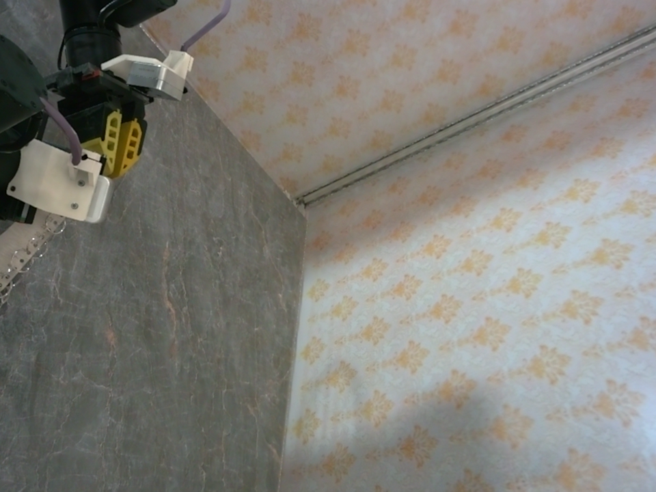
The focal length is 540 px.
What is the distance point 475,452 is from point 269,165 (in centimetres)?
77.3

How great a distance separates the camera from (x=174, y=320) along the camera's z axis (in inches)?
28.76

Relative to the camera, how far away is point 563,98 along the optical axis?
1.030 metres

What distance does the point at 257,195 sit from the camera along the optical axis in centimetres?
105.8

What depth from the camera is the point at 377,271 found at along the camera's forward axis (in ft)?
3.275

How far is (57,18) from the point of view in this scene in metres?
0.748

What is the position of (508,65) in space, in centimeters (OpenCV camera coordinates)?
(34.4, -34.4, 104.2)

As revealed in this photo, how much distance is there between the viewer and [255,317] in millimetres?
898

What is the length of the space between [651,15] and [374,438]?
0.867m

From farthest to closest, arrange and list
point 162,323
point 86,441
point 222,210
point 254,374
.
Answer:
point 222,210, point 254,374, point 162,323, point 86,441

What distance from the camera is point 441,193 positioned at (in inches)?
41.19

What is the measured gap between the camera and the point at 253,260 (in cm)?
95.7

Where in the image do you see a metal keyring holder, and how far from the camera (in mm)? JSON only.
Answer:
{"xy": [19, 238], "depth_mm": 534}

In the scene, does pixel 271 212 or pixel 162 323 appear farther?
pixel 271 212

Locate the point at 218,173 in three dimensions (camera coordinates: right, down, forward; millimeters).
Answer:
(-195, -129, 963)

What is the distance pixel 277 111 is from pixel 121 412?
0.719 m

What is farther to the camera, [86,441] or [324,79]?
[324,79]

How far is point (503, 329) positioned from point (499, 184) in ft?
1.010
